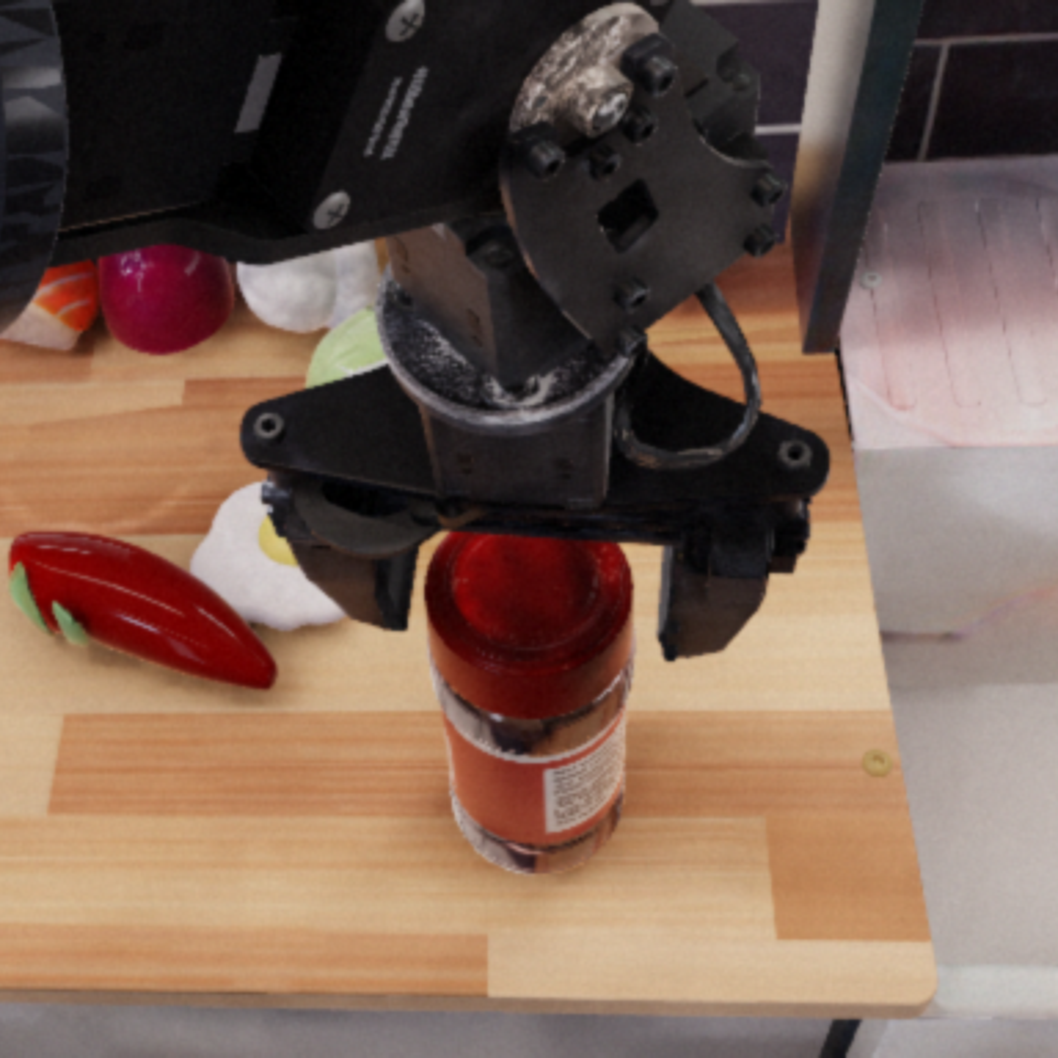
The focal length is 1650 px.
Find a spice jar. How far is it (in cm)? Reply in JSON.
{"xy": [500, 800], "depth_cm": 37.8}
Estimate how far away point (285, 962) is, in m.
0.40
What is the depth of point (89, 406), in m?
0.51
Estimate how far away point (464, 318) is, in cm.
22.6
